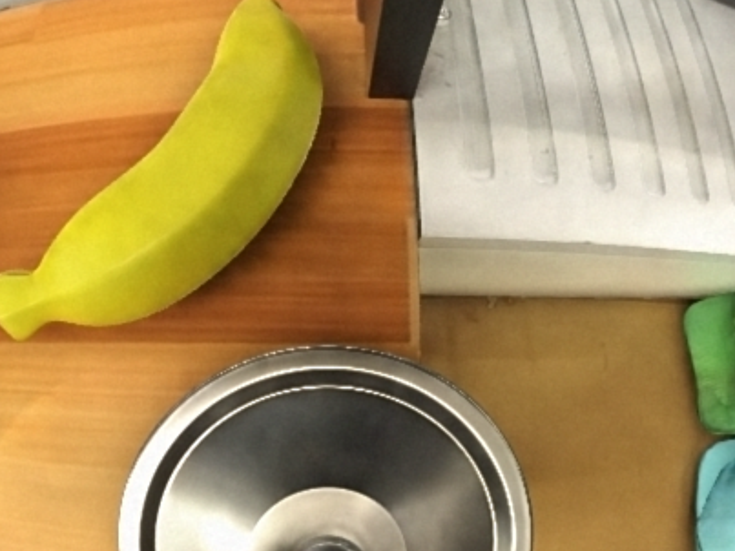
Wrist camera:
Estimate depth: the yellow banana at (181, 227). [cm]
Depth: 9 centimetres.
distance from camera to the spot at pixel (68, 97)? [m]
The spot at pixel (68, 97) sits about 0.12 metres away.
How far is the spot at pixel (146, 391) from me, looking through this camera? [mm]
The spot at pixel (146, 391) sits about 111 millimetres away.
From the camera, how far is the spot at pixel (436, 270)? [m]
The camera is 0.18 metres from the spot at pixel (436, 270).
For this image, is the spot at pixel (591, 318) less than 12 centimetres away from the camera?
no
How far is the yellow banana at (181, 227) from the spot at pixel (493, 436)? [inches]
It's about 3 inches.
